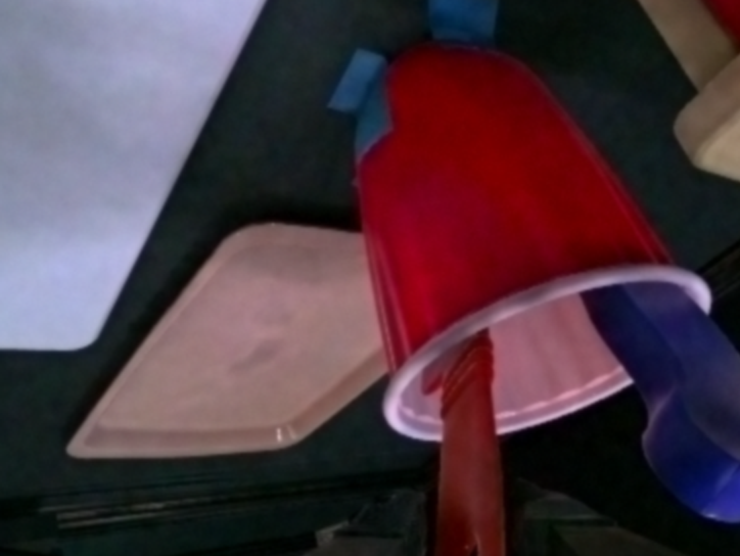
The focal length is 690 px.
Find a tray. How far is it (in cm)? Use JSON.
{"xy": [290, 320], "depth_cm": 34.6}
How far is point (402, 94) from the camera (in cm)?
20.9
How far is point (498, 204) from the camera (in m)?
0.178
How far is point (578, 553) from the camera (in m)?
0.102
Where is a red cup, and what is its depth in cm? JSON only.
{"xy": [466, 185], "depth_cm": 18.4}
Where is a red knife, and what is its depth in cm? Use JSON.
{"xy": [478, 511], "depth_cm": 12.6}
